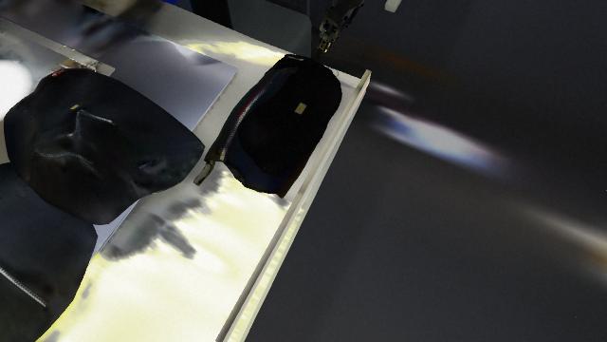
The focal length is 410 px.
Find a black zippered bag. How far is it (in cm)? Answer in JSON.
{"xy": [302, 112], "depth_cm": 79.8}
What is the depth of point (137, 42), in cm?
90.2
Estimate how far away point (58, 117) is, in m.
0.738
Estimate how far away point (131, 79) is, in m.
0.853
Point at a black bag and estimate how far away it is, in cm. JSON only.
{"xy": [244, 173], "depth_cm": 74.5}
